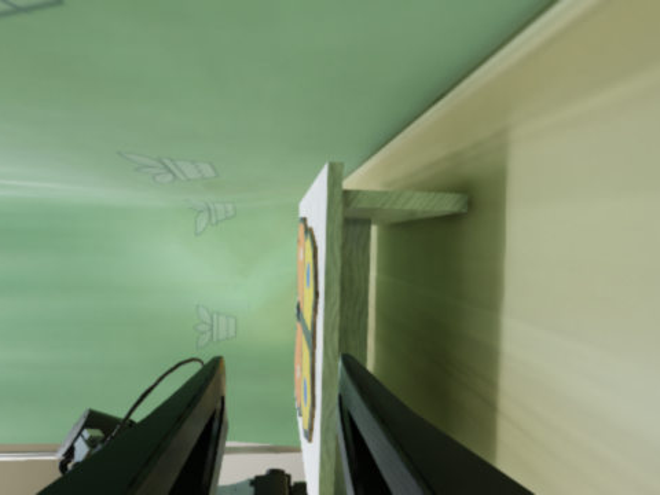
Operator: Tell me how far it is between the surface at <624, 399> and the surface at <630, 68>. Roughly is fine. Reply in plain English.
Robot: The actual distance between the surface at <624, 399> and the surface at <630, 68> is close to 12 centimeters.
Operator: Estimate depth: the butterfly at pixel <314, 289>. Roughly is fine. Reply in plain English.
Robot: The z-distance from the camera to the butterfly at pixel <314, 289> is 19 centimeters.
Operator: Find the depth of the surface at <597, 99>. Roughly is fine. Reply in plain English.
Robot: Along the camera's viewing axis, the surface at <597, 99> is 13 centimeters out.
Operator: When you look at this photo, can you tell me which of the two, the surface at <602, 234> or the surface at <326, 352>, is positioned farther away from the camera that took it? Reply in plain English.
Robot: Depth comparison of the surface at <602, 234> and the surface at <326, 352>: the farther is the surface at <326, 352>.
